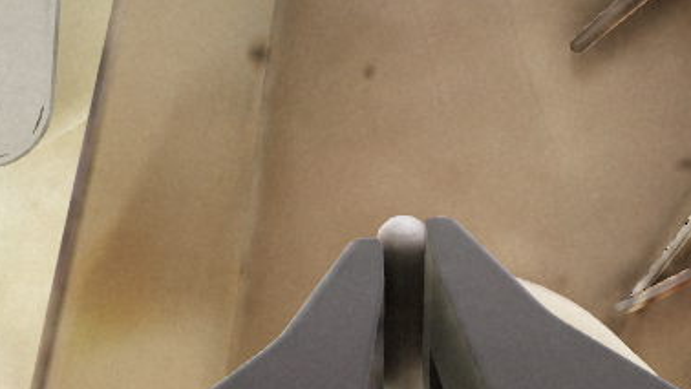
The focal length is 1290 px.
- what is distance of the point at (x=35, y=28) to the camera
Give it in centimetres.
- 84.5 cm.
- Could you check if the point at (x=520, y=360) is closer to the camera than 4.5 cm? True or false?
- False.
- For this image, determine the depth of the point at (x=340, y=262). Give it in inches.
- 4.8 in.
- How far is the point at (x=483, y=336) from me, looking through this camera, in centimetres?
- 9.0 cm.
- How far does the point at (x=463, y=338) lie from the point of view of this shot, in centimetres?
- 9.2 cm.
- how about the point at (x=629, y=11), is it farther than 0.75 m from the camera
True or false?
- False.
